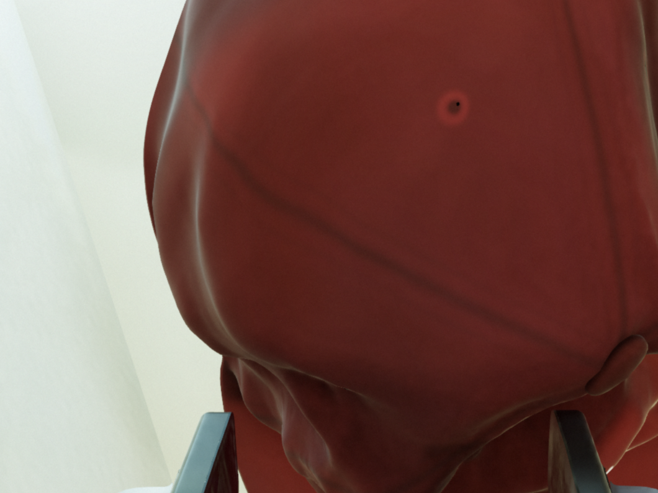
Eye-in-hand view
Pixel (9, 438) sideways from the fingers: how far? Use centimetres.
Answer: 13.5cm to the left
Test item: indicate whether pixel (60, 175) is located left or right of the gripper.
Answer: Left
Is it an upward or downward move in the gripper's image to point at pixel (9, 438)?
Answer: Down
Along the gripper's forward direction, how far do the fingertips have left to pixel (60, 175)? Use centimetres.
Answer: 23.1cm
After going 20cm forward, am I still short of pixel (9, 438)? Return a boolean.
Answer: False
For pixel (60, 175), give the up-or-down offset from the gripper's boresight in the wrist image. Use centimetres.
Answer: 0.5cm up
